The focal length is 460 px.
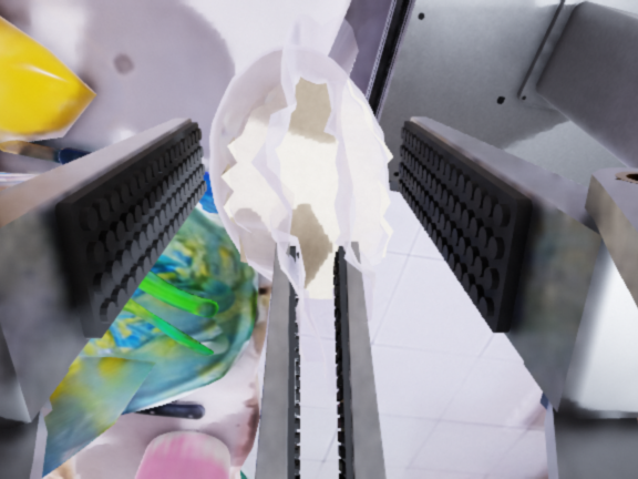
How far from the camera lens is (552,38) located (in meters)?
0.692

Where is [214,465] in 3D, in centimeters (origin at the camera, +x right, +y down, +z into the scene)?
(-13.7, 29.4, 59.4)

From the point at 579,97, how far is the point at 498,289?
682 millimetres

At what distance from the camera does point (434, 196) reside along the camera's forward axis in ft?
0.314

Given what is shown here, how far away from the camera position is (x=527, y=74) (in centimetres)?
73.1

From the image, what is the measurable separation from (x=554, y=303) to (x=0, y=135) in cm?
40.9

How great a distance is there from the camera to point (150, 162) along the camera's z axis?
85 millimetres

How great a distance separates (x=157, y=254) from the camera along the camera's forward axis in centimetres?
8.7

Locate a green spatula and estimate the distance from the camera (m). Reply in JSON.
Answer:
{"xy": [183, 301], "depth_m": 0.437}

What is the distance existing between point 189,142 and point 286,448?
0.085 metres

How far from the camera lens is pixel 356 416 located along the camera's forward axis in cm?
12.8

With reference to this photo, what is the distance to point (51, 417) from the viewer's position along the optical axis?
18.64 inches

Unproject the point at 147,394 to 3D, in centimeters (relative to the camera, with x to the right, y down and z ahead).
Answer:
(-20.3, 18.3, 53.9)

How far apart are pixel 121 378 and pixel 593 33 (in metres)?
0.740

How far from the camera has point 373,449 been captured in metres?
0.125

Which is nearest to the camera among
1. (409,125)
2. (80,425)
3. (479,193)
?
(479,193)

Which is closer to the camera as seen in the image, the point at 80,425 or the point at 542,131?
the point at 80,425

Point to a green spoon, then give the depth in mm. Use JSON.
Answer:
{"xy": [178, 334], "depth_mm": 458}

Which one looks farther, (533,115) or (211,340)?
(533,115)
